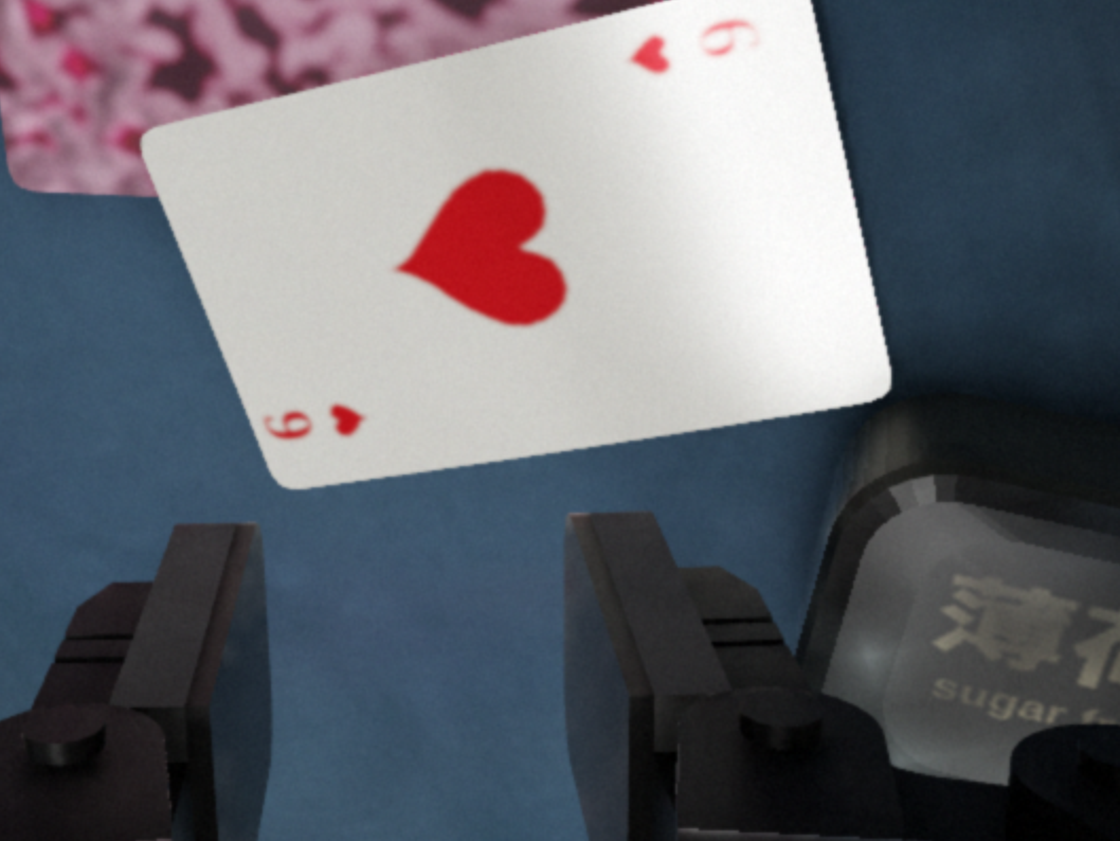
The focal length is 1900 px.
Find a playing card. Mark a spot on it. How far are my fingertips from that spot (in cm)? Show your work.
Where the fingertips would meet: pixel (417, 658), depth ≈ 15.3 cm
Playing card: pixel (568, 280), depth ≈ 24.2 cm
Ahead = object depth − fingertip depth = 24.2 − 15.3 = 8.9 cm
Right of the fingertips ≈ 2.3 cm
Down from the fingertips ≈ -3.9 cm
Total distance = √(ahead² + right² + down²) = √(8.9² + 2.3² + (-3.9)²) = 10.0 cm
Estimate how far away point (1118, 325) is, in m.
0.230
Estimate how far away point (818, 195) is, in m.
0.228
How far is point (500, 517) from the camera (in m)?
0.266
